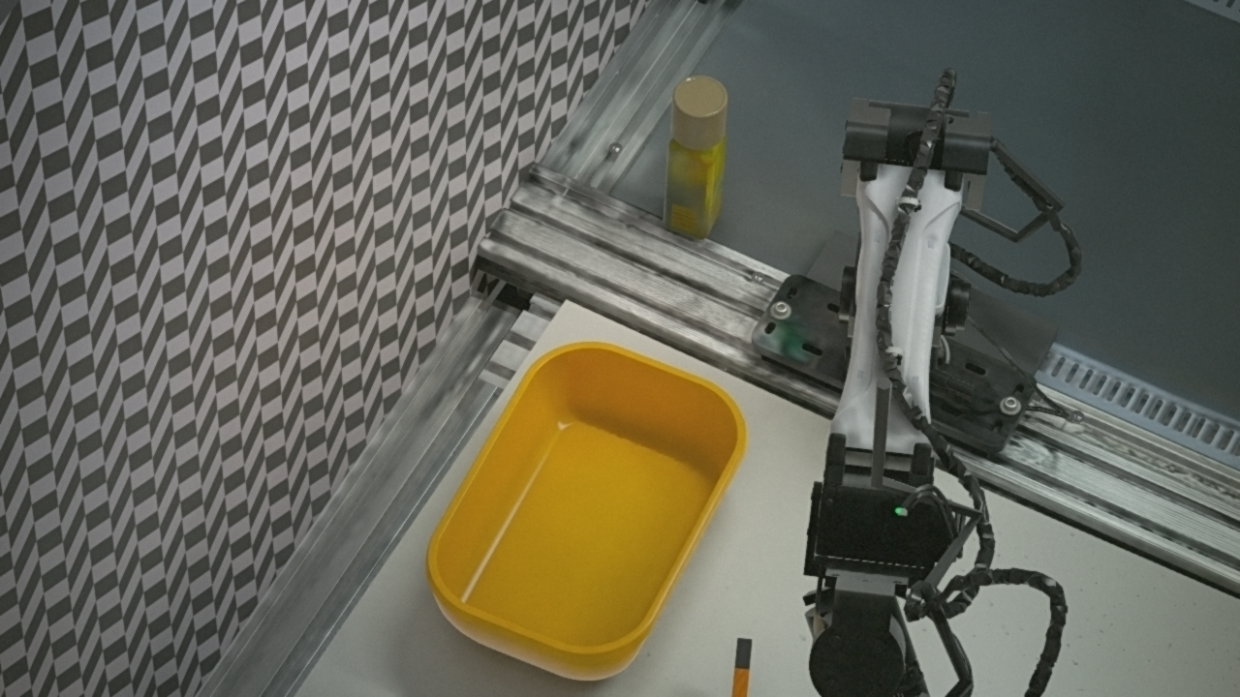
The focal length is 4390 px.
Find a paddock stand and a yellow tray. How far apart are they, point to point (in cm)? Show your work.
Paddock stand: at (744, 643), depth ≈ 295.2 cm
Yellow tray: at (548, 512), depth ≈ 307.0 cm
Gap in the image plane ≈ 15.8 cm
Depth gap = 307.0 - 295.2 = 11.8 cm
Total distance = √(gap in the image plane² + depth gap²) = √(15.8² + 11.8²) = 19.7 cm
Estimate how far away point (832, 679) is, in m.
2.592
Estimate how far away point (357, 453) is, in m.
3.147
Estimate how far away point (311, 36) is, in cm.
271.5
